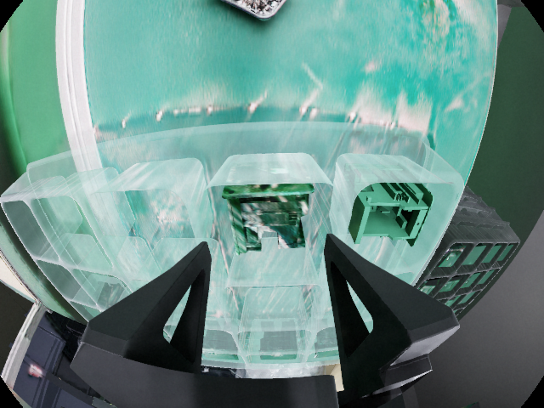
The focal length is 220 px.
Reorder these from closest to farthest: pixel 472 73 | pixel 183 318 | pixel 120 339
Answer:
pixel 120 339 < pixel 183 318 < pixel 472 73

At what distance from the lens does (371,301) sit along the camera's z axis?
0.200 feet

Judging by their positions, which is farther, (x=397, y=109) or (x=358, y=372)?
(x=397, y=109)

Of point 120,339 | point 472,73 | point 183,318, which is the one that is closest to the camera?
point 120,339

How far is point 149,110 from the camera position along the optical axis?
0.152 meters

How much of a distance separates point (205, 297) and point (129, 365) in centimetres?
6.8

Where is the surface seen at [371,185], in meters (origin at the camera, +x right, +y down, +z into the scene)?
(0.078, -0.014, 0.161)

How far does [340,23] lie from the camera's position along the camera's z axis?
0.388 feet

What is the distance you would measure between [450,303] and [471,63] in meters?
0.604

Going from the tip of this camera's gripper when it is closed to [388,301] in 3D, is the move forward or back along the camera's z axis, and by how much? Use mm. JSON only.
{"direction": "back", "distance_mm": 64}

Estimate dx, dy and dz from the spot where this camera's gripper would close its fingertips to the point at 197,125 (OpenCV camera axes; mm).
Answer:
(-56, -85, 45)

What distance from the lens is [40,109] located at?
13.4 centimetres

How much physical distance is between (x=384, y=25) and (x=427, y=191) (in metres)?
0.132

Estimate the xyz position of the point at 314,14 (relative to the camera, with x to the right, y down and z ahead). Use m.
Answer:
(0.030, -0.135, 0.115)

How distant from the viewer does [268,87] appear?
0.147 m

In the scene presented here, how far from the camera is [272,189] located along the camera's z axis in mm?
140

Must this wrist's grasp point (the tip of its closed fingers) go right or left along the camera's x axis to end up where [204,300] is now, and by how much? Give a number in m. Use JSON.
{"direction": "left", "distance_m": 0.032}

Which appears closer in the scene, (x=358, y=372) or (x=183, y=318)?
(x=358, y=372)

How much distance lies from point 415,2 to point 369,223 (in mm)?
195

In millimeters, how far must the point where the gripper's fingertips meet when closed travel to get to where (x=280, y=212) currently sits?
39

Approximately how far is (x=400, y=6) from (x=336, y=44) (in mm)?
72

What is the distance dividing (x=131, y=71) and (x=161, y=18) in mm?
50

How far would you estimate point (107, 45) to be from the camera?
11.4 cm

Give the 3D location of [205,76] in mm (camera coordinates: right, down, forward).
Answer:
(-50, -94, 141)

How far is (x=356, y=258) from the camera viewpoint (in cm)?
8.1

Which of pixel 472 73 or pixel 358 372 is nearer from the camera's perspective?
pixel 358 372

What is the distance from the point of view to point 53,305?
1.362ft
